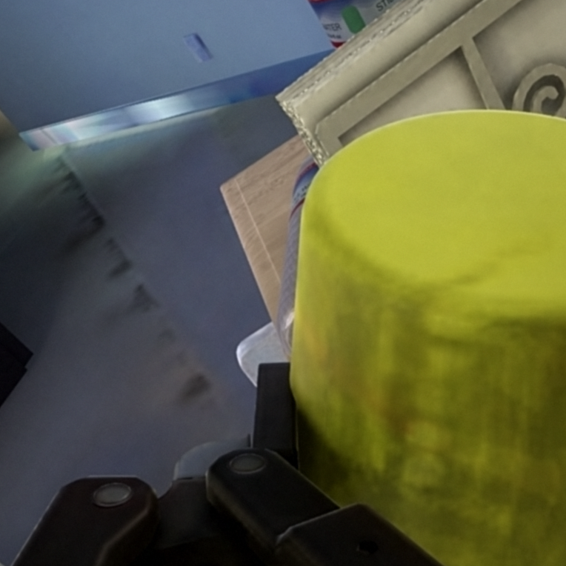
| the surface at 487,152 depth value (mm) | 137 |
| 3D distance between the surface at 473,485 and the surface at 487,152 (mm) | 52 |
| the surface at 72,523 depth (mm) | 107 |
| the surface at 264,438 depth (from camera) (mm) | 131 |
